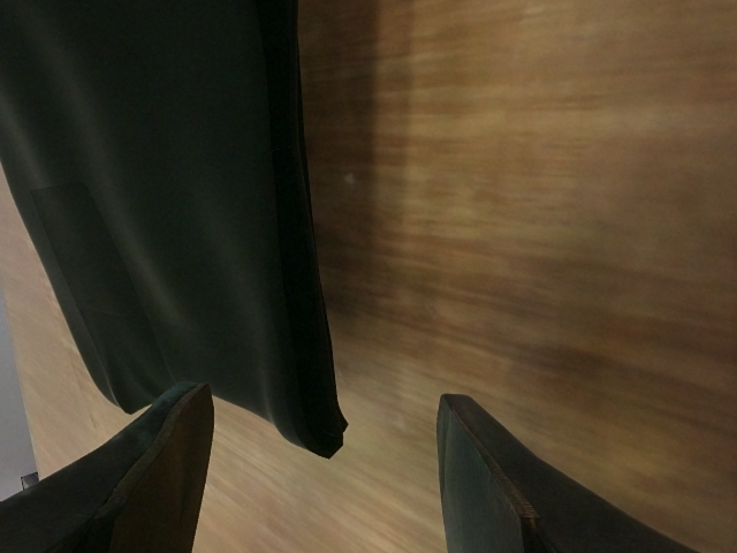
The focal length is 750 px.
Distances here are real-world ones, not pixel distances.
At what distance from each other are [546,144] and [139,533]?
9.4cm

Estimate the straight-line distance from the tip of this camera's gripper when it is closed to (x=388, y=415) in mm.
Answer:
55

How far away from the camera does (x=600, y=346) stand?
0.138 metres

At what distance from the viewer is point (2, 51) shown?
22.5cm

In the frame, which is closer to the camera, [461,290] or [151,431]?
[151,431]

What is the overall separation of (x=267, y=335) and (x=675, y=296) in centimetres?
8.5

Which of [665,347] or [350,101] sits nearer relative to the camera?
[665,347]

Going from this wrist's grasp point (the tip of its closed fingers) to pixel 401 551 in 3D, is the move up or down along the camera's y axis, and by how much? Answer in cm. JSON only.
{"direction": "down", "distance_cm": 5.5}

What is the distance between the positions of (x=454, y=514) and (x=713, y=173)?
0.235ft

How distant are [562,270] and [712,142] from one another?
0.121 feet

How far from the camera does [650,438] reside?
0.440 ft

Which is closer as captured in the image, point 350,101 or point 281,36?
point 281,36

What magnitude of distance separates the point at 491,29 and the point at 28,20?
0.426 ft

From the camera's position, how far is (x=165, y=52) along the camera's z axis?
0.515 feet

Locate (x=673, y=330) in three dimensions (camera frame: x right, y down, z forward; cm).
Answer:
(5.1, 0.9, 12.6)

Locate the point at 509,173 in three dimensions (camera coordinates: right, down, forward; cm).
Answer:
(2.8, -2.0, 14.6)

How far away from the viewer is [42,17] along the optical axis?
0.625ft

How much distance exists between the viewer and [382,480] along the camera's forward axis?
0.203 m

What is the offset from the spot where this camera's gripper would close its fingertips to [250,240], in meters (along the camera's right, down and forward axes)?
(-0.016, -0.028, 0.010)

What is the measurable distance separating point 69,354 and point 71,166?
0.226 m

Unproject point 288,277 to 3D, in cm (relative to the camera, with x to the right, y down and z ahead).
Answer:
(-1.8, 0.0, 16.8)

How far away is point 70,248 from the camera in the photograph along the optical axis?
10.08 inches

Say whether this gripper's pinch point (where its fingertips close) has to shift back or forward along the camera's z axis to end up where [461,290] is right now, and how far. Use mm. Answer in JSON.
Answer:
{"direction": "forward", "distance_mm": 20}

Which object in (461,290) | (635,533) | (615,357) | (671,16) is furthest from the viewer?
(461,290)

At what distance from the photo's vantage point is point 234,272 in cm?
17.0

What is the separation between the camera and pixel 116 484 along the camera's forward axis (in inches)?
3.80

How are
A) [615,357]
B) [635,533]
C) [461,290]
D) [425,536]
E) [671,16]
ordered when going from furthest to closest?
[425,536]
[461,290]
[615,357]
[671,16]
[635,533]
